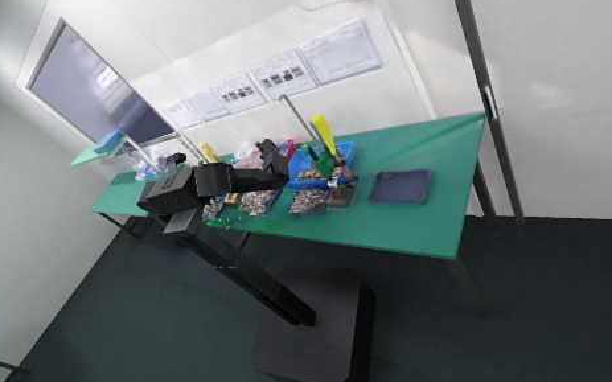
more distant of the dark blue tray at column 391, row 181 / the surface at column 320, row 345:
the surface at column 320, row 345
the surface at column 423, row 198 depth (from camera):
120 cm
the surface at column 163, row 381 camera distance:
226 cm
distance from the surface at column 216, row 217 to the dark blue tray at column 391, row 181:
108 cm
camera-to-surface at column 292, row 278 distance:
197 cm
